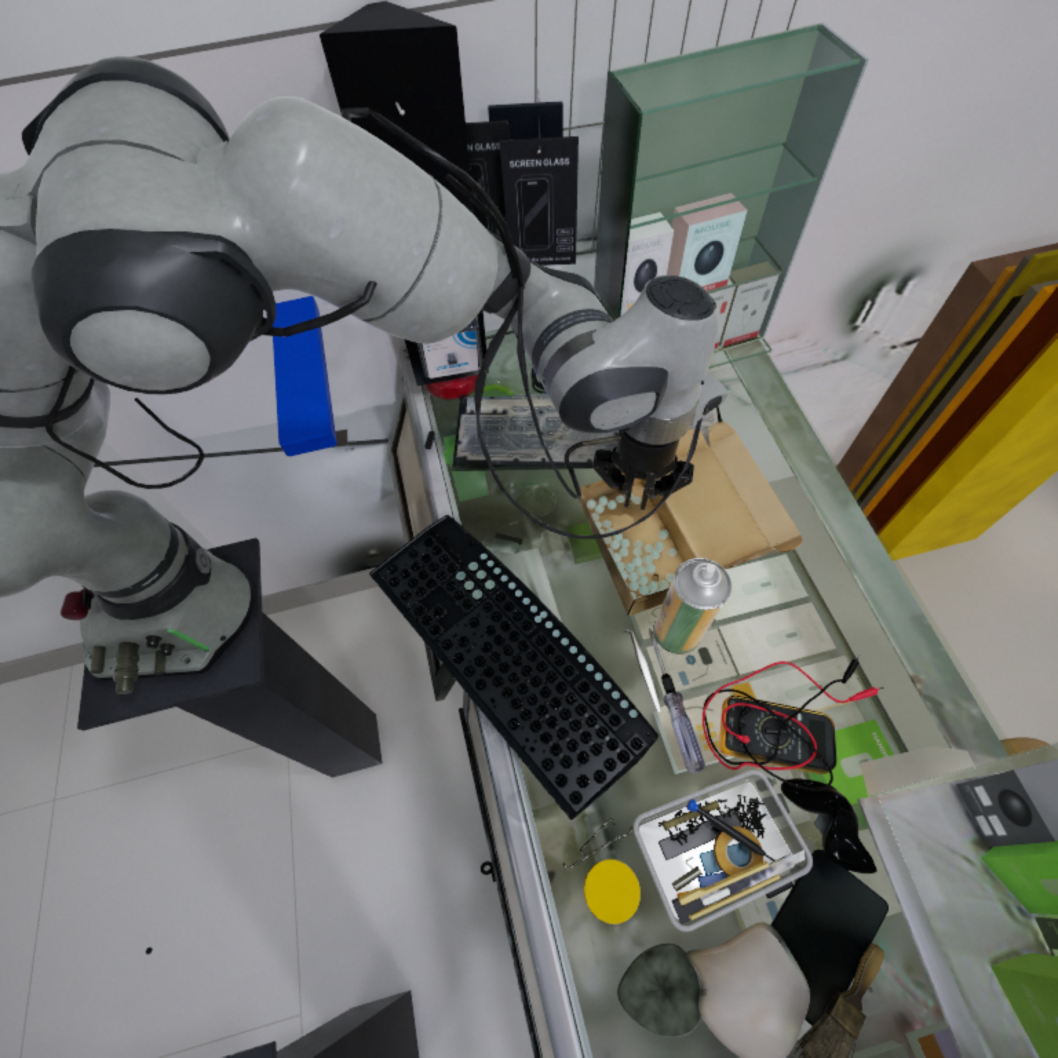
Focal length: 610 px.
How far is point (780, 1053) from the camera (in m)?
0.594
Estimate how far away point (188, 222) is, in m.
0.336
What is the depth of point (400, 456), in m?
1.234
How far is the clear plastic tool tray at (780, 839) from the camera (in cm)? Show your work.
Actual span ≈ 16.8 cm
Opposite edges: (653, 879), (786, 812)
Span in pixels = √((786 − 653)² + (879 − 812)²) = 149 px
Distance from the camera = focal length × actual span / span in pixels = 610 × 16.8 / 149 = 68.8 cm
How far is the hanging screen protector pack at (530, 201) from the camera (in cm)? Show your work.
Actual span ≈ 9.7 cm
Opposite edges: (504, 201), (577, 201)
Span in pixels = 577 − 504 = 73 px
Distance from the camera = focal length × actual span / span in pixels = 610 × 9.7 / 73 = 81.1 cm
